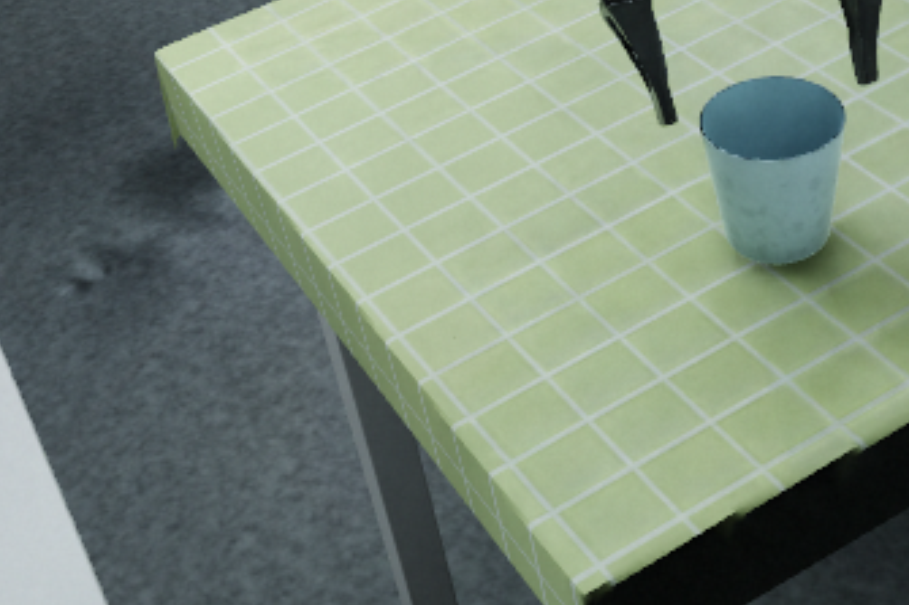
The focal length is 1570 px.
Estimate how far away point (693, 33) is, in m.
1.055
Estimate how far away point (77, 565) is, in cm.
78.9
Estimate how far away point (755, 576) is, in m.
0.766
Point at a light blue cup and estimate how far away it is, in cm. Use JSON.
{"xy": [788, 221], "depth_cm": 83.4}
